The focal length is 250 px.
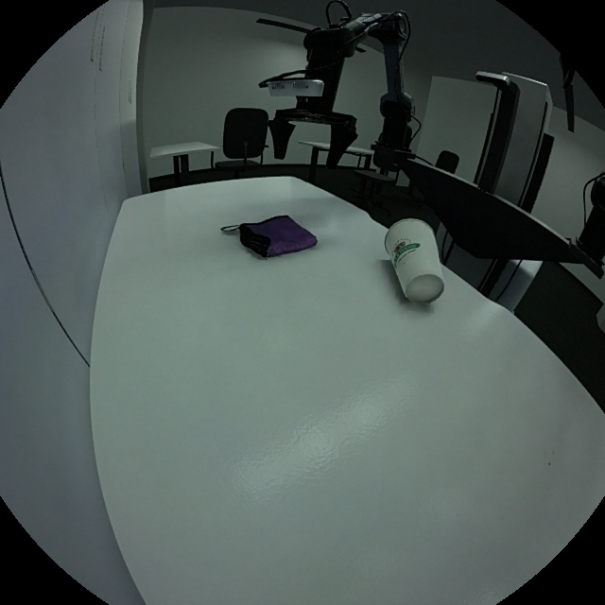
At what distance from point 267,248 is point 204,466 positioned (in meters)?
0.29

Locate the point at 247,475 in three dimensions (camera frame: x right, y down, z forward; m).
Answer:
(-0.040, 0.124, 0.144)

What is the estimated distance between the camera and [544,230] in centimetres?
34.7

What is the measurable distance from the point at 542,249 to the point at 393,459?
0.58 m

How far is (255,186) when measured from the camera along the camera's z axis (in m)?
0.68

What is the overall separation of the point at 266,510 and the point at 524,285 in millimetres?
950

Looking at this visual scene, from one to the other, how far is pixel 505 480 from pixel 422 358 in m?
0.17

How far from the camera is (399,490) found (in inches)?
5.54

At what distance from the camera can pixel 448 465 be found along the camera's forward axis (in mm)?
154

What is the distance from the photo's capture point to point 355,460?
0.526ft

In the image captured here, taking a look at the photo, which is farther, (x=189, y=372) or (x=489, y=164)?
(x=489, y=164)

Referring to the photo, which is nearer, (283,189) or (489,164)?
(489,164)

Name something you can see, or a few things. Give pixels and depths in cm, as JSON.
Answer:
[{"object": "white paper cup", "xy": [423, 261], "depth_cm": 29.2}, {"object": "purple rag", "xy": [254, 236], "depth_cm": 38.4}]

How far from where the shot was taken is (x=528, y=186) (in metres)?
0.46

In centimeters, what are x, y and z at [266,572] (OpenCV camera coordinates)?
(-2.3, 17.4, 8.9)

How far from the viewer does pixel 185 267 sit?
1.072 feet

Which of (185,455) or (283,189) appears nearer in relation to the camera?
(185,455)

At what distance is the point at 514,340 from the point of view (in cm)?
28.2
